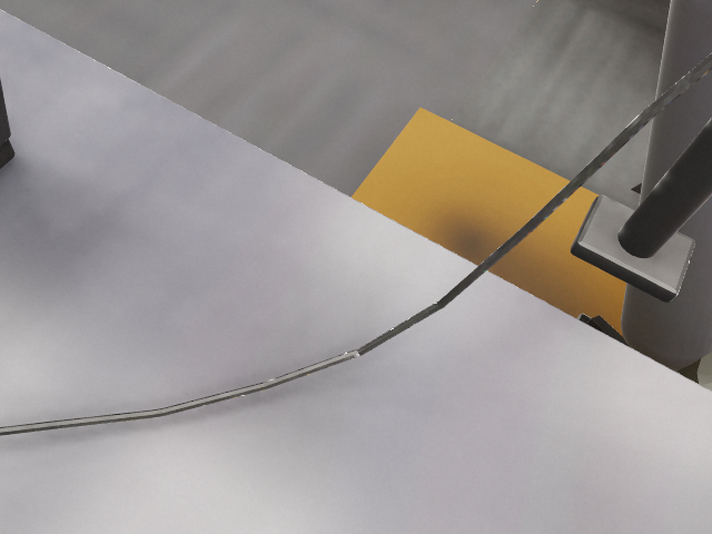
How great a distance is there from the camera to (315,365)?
1.045 feet

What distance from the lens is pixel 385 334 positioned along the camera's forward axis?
0.309m

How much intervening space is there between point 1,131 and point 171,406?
0.613 feet

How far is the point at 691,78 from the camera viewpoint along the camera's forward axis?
0.200 meters

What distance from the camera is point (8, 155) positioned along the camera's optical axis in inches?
15.09

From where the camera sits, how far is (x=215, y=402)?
314 mm

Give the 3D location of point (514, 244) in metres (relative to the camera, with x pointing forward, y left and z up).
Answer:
(0.262, -0.063, 0.009)

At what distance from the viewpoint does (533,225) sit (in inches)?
9.99

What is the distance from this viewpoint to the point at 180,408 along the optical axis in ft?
1.018

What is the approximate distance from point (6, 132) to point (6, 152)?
20 millimetres

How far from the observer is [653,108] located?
0.688ft

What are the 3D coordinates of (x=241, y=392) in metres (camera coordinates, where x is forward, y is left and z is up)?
(0.317, 0.056, -0.061)

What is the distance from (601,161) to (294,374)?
171 millimetres

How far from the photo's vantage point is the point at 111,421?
30.3 cm

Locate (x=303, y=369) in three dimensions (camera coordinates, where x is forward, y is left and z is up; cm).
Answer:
(31.9, 2.6, -5.0)
